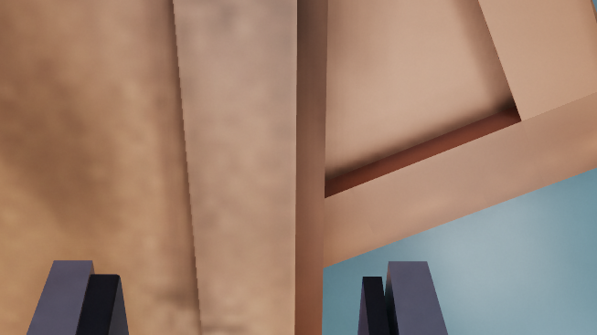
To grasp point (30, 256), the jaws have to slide left.
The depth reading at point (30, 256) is 0.111 m.
